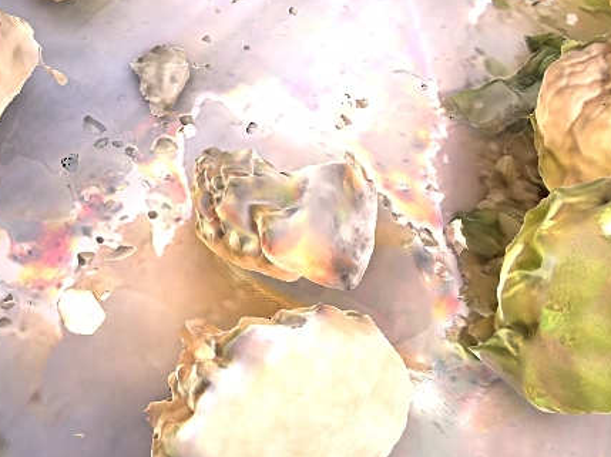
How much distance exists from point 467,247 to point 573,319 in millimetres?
121

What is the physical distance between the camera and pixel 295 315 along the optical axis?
0.898 ft

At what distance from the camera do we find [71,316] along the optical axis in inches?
13.78

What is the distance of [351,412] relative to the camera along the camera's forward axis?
0.836 ft

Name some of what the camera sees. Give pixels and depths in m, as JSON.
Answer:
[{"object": "cream cauliflower chunk", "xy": [268, 429], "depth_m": 0.243}]

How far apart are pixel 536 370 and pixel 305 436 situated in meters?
0.176

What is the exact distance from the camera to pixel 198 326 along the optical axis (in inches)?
12.82

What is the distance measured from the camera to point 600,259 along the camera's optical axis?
1.091 ft

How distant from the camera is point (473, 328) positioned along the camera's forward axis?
1.333 feet

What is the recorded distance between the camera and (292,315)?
0.897ft

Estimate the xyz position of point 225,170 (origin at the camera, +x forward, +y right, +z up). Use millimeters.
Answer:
(334, -39, 26)

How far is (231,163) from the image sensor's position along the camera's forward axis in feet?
1.114

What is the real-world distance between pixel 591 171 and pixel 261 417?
1.022 feet

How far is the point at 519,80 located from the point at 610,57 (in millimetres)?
154

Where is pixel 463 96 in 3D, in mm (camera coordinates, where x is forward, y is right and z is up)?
(526, 135, 104)
